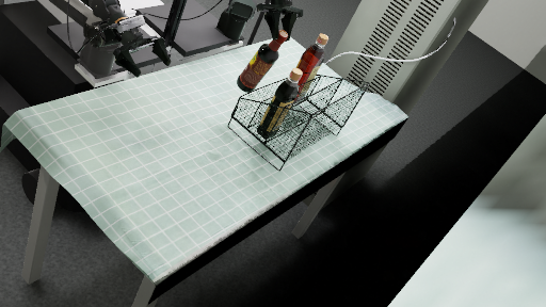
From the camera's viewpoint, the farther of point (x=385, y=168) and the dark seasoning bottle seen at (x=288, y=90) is point (x=385, y=168).
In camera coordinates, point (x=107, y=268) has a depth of 2.07 meters.
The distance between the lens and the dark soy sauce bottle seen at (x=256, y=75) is 1.63 meters.
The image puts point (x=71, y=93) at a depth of 1.96 meters.
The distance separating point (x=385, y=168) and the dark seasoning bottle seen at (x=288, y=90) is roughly 1.82 meters.
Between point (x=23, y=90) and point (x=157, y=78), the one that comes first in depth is point (x=157, y=78).
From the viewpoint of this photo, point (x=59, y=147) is 1.40 meters away.
